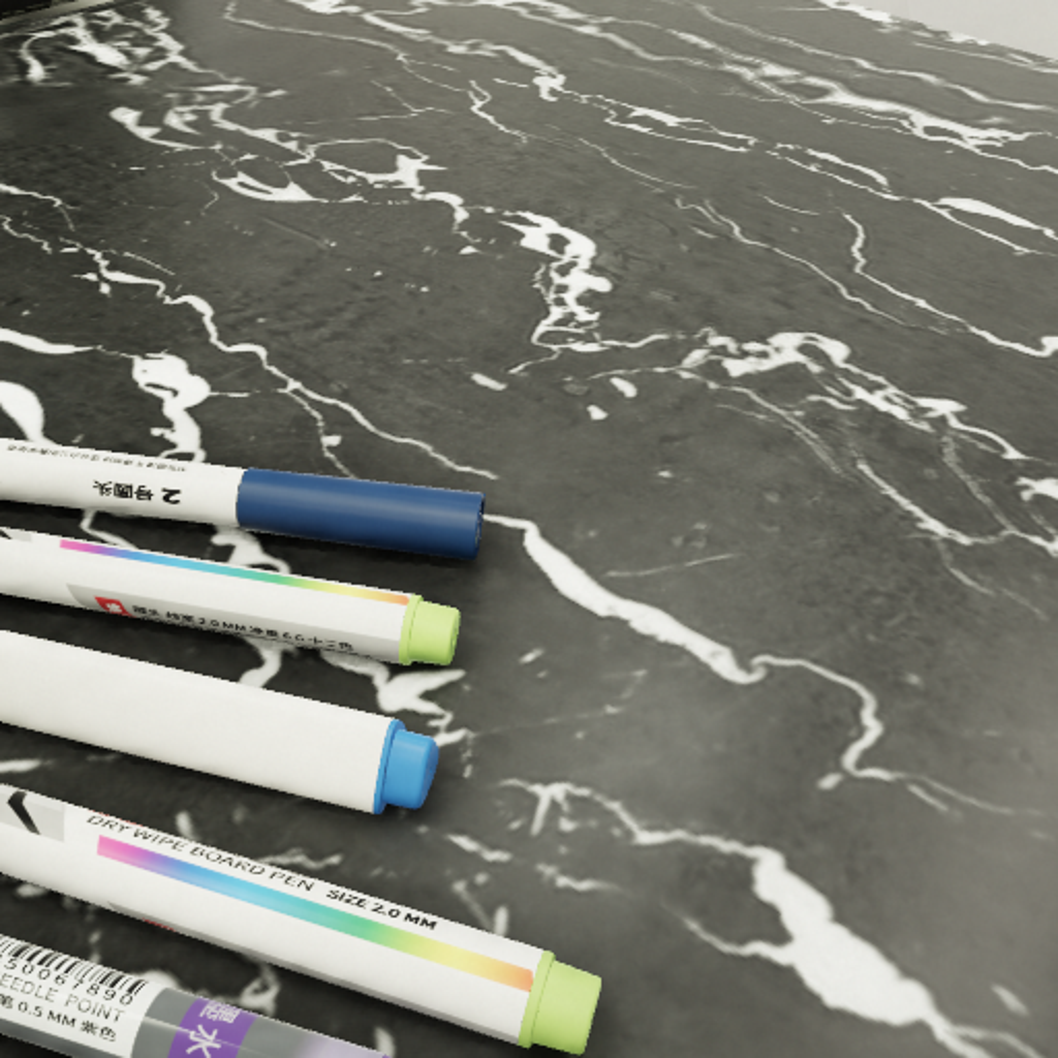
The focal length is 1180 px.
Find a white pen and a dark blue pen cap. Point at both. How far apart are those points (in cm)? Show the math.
White pen: pixel (141, 484), depth: about 19.8 cm
Dark blue pen cap: pixel (308, 517), depth: about 19.8 cm
Difference across the image: about 2.9 cm
Depth difference = 19.8 - 19.8 = 0.0 cm
Distance = sqrt(difference across the image^2 + depth difference^2) = sqrt(2.9^2 + 0.0^2) = 2.9 cm
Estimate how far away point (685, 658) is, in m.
0.190
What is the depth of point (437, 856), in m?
0.159
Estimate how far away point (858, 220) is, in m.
0.319
